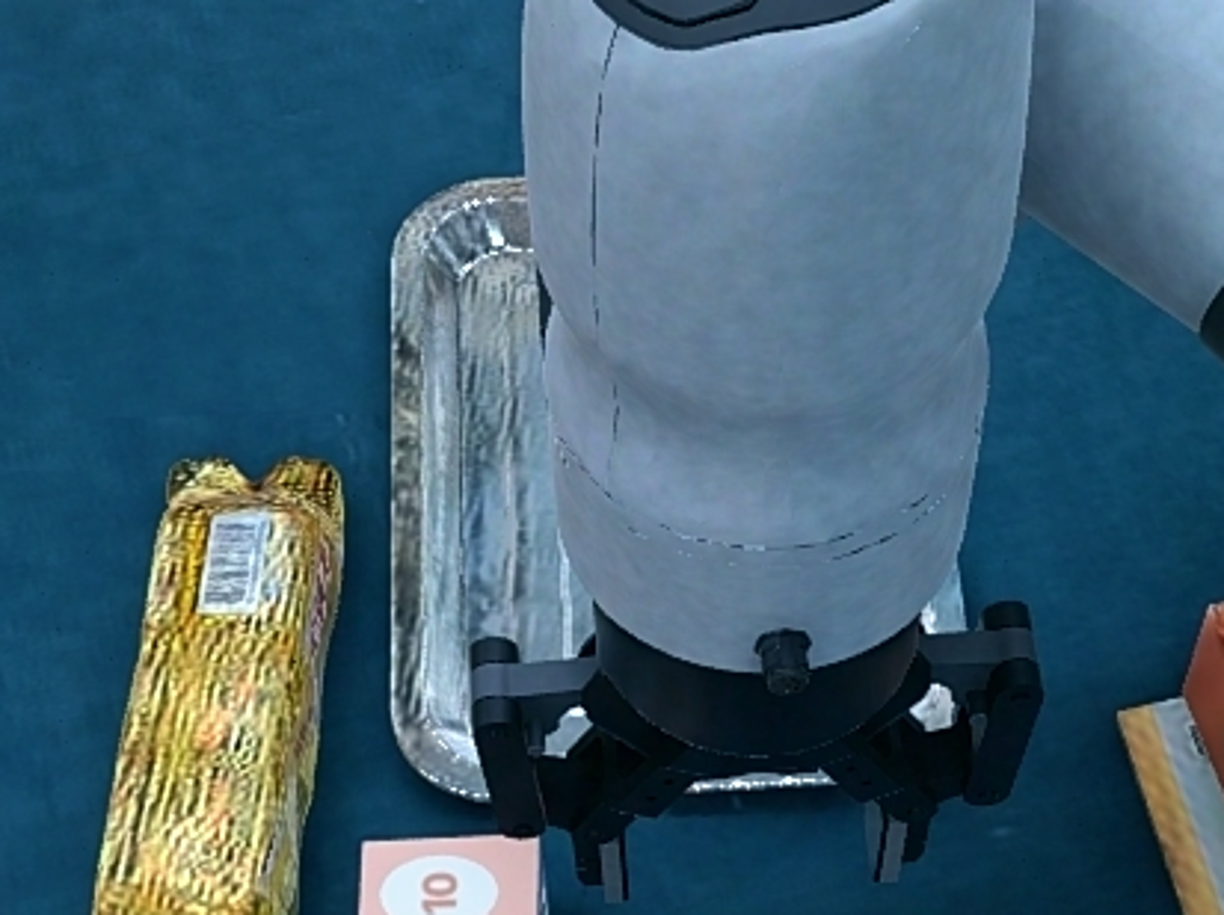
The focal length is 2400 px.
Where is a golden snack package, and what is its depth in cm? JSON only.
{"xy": [223, 738], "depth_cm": 72.1}
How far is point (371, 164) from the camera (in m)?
0.901
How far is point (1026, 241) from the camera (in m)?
0.879
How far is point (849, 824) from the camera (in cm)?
75.9
